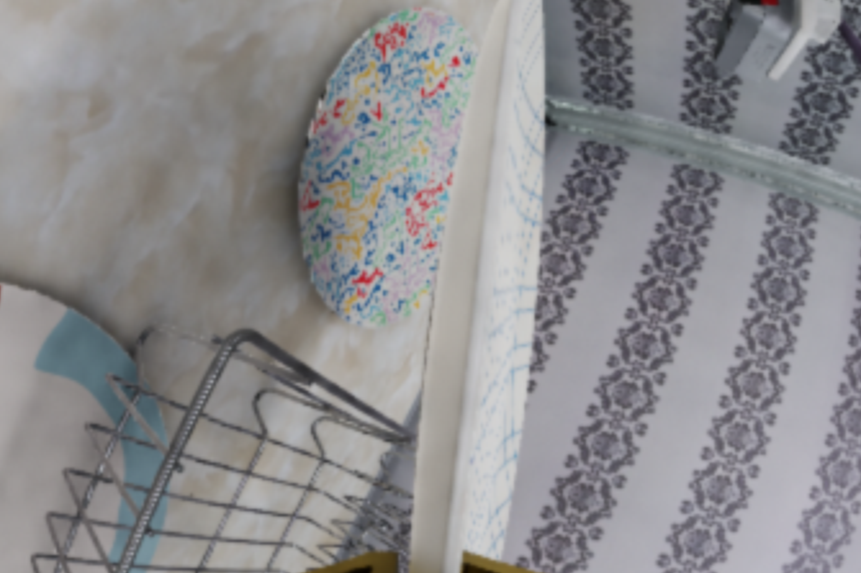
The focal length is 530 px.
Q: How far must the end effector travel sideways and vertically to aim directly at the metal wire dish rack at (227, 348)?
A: Left: 2.4 inches and up: 0.5 inches.
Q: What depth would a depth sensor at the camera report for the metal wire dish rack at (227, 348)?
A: 6.1 inches.
